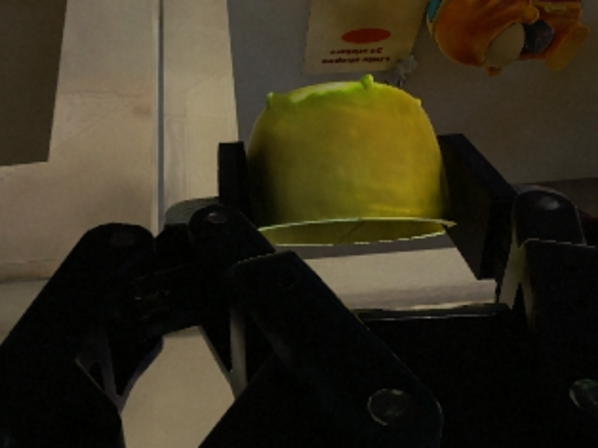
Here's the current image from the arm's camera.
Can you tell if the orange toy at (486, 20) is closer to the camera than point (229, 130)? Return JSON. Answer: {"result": false}
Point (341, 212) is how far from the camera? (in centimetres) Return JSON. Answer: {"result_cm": 14.0}
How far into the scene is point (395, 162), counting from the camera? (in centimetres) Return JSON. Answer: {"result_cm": 14.5}
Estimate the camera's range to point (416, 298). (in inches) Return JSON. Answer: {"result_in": 12.4}
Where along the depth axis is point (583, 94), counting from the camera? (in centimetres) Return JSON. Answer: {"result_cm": 69.7}
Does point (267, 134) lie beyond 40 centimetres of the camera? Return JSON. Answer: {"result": false}
